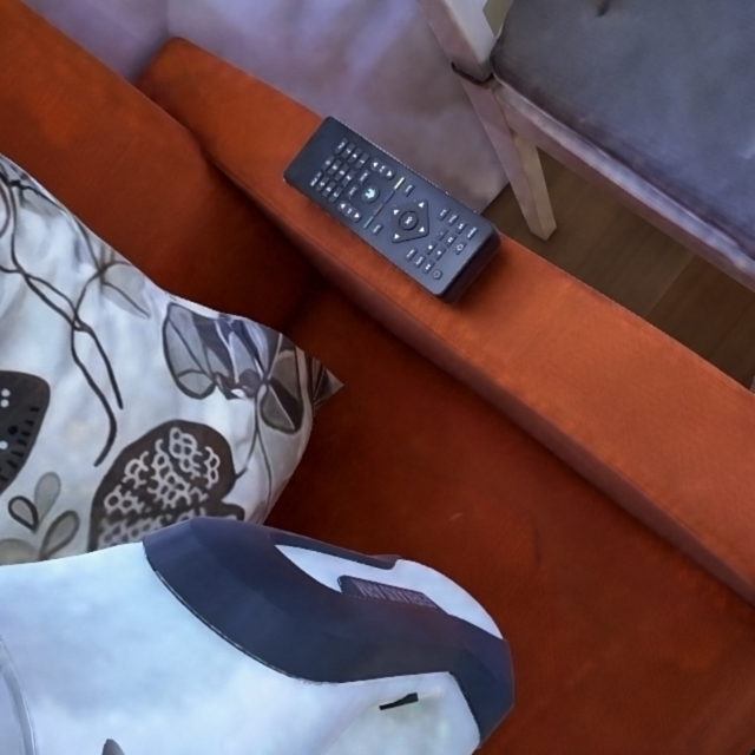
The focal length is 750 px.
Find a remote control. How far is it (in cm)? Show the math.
Position in the image: (428, 216)
Opposite edges: (365, 244), (418, 174)
Apparent size = √((418 − 365)² + (244 − 174)²) = 88 px
Physical size ≈ 5.5 cm
Depth = focal length × physical size / apparent size = 750 × 5.5 / 88 = 46.9 cm
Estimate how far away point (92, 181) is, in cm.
56.1
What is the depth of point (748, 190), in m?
0.59
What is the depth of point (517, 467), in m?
0.63
